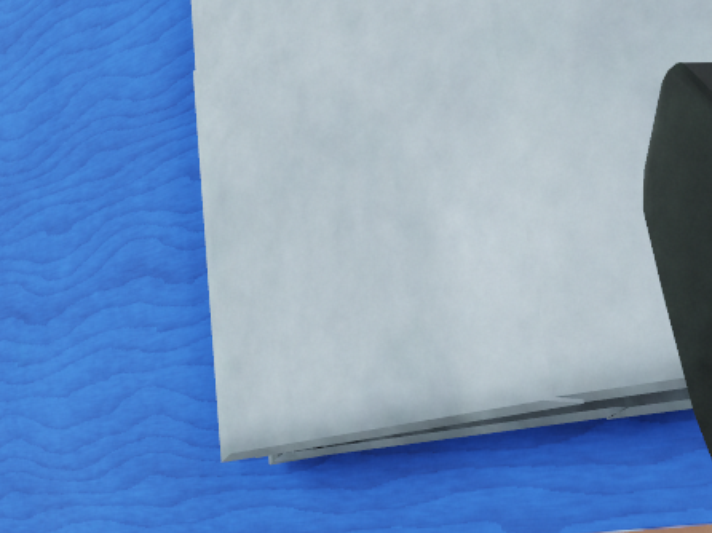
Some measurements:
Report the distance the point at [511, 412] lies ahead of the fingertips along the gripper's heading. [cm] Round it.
10
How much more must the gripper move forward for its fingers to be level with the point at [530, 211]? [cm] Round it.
11
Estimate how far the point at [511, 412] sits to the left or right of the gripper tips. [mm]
right 45
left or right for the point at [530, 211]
right
